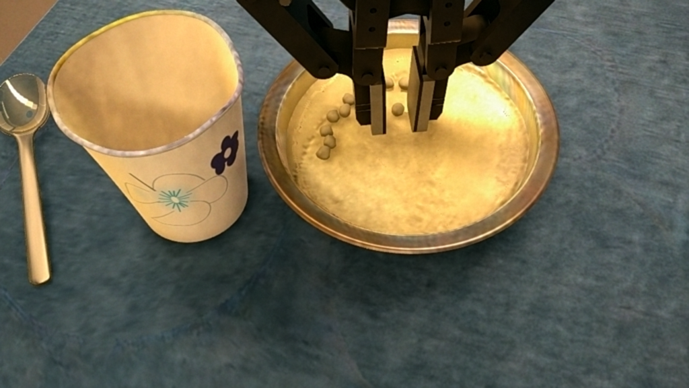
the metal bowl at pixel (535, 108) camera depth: 0.31 m
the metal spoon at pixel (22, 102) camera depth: 0.37 m
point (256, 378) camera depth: 0.28 m
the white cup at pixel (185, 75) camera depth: 0.31 m
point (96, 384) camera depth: 0.28 m
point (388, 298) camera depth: 0.30 m
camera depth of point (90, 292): 0.31 m
